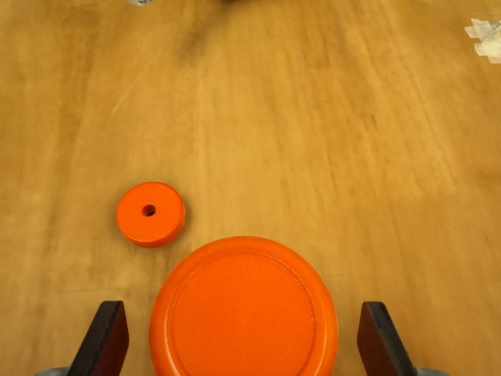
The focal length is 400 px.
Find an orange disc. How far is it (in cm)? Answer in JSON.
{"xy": [137, 197], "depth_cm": 22.3}
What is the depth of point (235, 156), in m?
0.25
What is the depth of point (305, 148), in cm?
25.2
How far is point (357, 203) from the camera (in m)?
0.23
